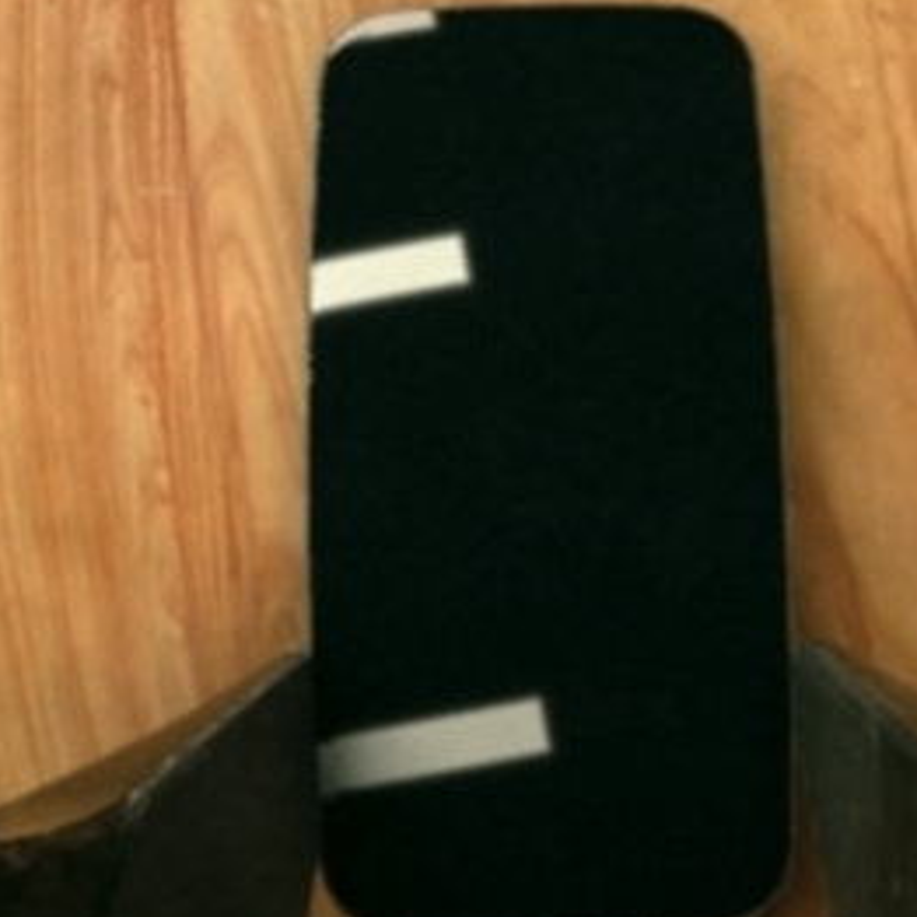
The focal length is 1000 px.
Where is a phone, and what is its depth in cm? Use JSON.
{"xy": [582, 558], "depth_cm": 14.1}
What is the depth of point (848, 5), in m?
0.15
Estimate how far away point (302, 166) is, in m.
0.15
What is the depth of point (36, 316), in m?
0.16
